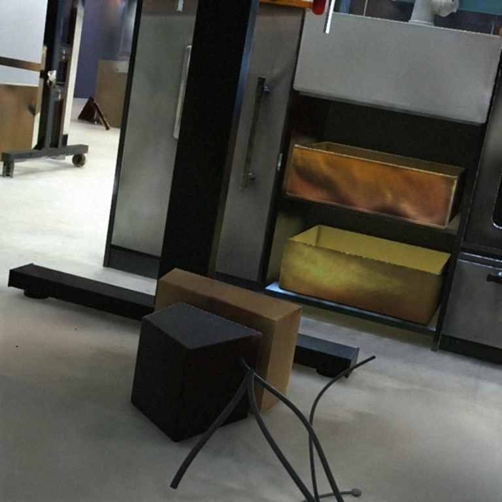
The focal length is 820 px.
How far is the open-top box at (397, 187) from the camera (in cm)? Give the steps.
Real span ≈ 32.0 cm
Opposite edges: (291, 166), (461, 200)
Span in pixels = √((461 − 291)² + (200 − 166)²) = 173 px
Depth = focal length × real span / span in pixels = 820 × 32.0 / 173 = 151.7 cm
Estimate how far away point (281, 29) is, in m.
1.478
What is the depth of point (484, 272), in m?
1.433
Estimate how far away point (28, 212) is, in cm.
209.3
